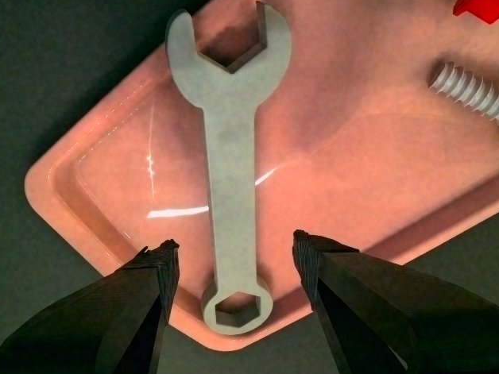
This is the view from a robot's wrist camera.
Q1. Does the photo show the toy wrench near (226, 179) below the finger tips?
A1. no

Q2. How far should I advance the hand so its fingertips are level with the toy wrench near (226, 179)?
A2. approximately 0.021 metres

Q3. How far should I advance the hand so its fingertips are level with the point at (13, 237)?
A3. approximately 0.042 metres

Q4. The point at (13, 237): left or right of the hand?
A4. left

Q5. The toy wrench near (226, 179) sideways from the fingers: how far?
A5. left 0.003 metres

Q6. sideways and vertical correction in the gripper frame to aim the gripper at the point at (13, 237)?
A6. left 0.109 metres, down 0.024 metres

